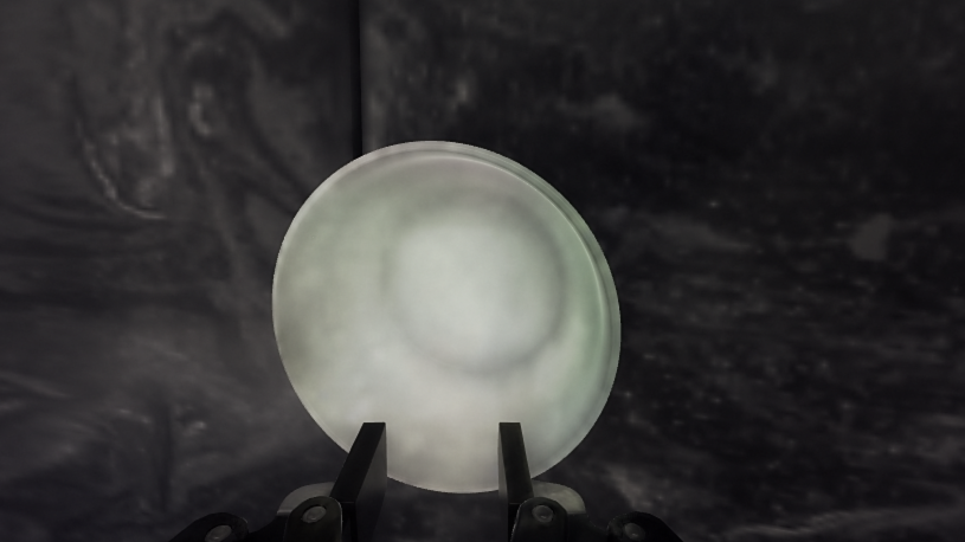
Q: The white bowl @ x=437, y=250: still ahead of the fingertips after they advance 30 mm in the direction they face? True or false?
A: True
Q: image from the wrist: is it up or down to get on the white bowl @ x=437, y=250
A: I'd say up.
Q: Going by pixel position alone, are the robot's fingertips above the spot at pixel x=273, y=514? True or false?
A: True.
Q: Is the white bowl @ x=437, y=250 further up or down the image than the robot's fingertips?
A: In the image, the white bowl @ x=437, y=250 appears further up.
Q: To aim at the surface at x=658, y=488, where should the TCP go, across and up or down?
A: Shift it 82 mm to the right and 42 mm down.
